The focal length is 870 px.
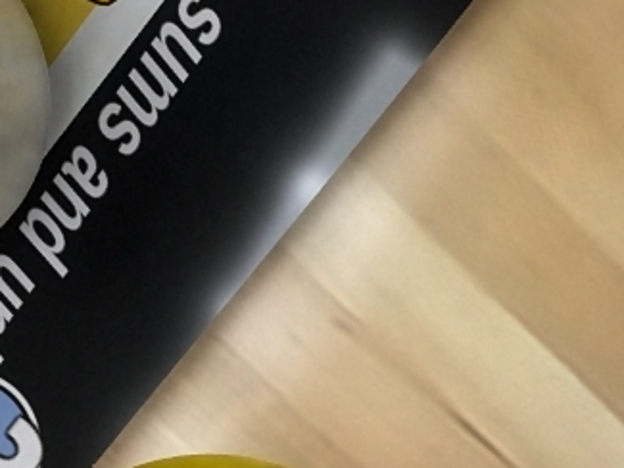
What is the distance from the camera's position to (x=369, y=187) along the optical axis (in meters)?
0.205

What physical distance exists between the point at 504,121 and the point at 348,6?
0.046 m

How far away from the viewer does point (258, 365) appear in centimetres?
20.9

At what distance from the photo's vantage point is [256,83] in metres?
0.191

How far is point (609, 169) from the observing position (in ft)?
0.683

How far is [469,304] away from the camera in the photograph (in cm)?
21.0

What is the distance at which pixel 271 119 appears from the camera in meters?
0.193

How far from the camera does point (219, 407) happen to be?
0.689 ft

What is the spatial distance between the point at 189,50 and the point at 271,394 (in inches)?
3.27

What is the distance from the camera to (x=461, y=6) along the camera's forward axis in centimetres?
19.2

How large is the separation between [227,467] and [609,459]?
0.553ft

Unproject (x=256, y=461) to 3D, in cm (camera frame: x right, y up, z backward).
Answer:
(-0.5, -2.1, -7.8)

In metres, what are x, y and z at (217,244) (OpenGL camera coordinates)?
(-0.021, -0.002, -0.195)

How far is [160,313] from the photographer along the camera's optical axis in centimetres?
19.7

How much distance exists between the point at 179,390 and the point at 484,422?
0.075m

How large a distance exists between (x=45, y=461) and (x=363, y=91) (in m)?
0.112

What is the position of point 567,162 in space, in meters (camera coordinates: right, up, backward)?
(0.059, 0.017, -0.207)

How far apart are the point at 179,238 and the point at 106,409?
0.143 feet
